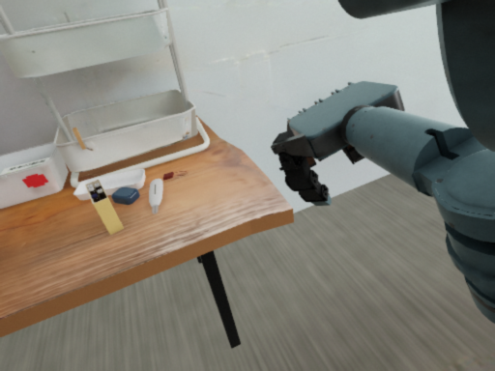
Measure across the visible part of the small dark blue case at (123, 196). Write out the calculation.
Physical size ≈ 7.0 cm
Edge pixels: (111, 196), (140, 196)
Size in the image = 140 − 111 = 29 px
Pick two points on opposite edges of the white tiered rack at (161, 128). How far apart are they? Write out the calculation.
Physical size ≈ 41.2 cm
Edge pixels: (41, 96), (178, 54)
Size in the image = √((178 − 41)² + (96 − 54)²) = 143 px
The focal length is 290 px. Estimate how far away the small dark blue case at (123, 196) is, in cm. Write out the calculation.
Depth = focal length × physical size ÷ size in the image = 290 × 7.0 ÷ 29 = 70.0 cm
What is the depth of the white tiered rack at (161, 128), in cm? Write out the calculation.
Depth = focal length × physical size ÷ size in the image = 290 × 41.2 ÷ 143 = 83.6 cm
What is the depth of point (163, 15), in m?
0.727
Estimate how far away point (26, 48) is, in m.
0.653
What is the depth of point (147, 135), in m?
0.845
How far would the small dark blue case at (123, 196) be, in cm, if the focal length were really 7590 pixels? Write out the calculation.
Depth = focal length × physical size ÷ size in the image = 7590 × 7.0 ÷ 29 = 1832.1 cm
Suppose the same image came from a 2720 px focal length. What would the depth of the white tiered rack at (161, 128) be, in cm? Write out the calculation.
Depth = focal length × physical size ÷ size in the image = 2720 × 41.2 ÷ 143 = 783.7 cm
